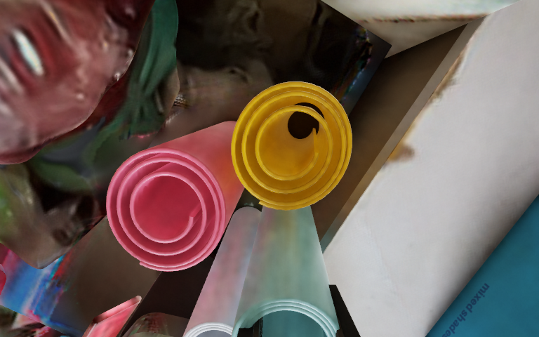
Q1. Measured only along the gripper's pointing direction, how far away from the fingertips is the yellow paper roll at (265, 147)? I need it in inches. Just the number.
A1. 1.4

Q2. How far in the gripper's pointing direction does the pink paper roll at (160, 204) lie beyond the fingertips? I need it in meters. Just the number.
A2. 0.038

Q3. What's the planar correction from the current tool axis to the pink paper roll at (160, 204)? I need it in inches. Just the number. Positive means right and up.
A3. (-3.0, 1.6)

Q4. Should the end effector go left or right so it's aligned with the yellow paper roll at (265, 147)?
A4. left

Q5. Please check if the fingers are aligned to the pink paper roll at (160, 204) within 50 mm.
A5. no

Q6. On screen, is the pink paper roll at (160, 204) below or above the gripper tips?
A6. above

